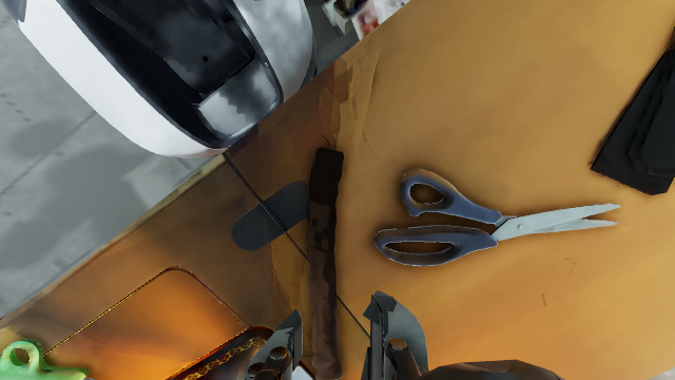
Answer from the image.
For this image, determine the depth of the dark brown fabric strip at pixel <325, 170>.
1: 0.326 metres 2: 0.175 metres 3: 0.094 metres
2
What is the depth value of the blue handled scissors at pixel <545, 219>?
1: 0.283 metres 2: 0.115 metres 3: 0.181 metres
3
the surface at <405, 202> further than 0.3 metres from cam
1: Yes 2: No
2
What depth would a depth sensor at the camera report for the surface at <581, 217>?
1: 0.181 metres 2: 0.039 metres 3: 0.084 metres
1
